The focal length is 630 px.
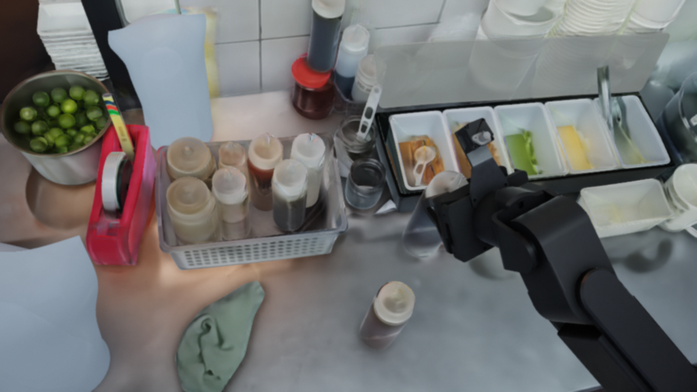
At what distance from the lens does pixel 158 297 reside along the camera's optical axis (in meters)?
0.937

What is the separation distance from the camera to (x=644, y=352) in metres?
0.548

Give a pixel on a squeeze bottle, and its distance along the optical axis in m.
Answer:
(347, 57), 1.011 m

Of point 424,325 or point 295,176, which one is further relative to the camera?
point 424,325

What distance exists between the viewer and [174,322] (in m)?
0.922

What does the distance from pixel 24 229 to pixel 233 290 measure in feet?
1.101

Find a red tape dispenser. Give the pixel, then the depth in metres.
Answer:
(114, 216), 0.907 metres

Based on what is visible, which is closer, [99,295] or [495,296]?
[99,295]

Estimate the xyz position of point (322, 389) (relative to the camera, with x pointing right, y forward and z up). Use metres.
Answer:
(-0.037, 0.901, -0.277)

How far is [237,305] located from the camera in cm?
91.1

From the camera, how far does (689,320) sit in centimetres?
101.0

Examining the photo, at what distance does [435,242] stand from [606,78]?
46.2cm

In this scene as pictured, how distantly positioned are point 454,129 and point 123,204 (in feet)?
1.790

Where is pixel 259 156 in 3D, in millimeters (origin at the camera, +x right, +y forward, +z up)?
(-125, 882, 55)

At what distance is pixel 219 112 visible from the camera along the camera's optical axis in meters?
1.094

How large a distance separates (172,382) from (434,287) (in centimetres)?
41.4

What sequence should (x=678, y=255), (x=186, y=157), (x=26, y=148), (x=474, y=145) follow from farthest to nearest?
(x=678, y=255)
(x=26, y=148)
(x=186, y=157)
(x=474, y=145)

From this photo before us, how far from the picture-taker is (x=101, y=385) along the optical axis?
34.33 inches

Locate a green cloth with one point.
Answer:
[197, 363]

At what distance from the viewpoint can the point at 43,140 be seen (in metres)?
0.927

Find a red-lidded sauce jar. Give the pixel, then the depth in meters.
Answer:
(312,105), 1.077 meters
